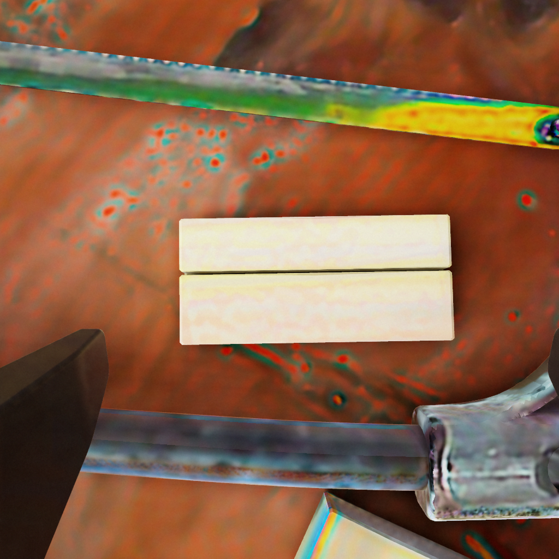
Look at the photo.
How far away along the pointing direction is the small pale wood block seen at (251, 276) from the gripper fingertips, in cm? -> 4 centimeters.
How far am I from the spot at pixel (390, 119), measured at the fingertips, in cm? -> 8 centimeters.
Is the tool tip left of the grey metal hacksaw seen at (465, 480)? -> Yes.
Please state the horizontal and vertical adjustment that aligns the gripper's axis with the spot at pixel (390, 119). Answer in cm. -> Right: 2 centimeters, then up: 4 centimeters.
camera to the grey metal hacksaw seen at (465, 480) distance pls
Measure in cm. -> 14 centimeters.
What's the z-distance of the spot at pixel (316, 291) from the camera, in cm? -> 15 centimeters.
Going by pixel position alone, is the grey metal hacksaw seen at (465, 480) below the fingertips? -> Yes.
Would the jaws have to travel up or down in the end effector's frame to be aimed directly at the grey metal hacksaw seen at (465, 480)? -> Down.
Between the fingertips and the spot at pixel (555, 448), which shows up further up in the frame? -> The fingertips.
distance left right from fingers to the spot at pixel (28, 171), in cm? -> Left: 9 centimeters.
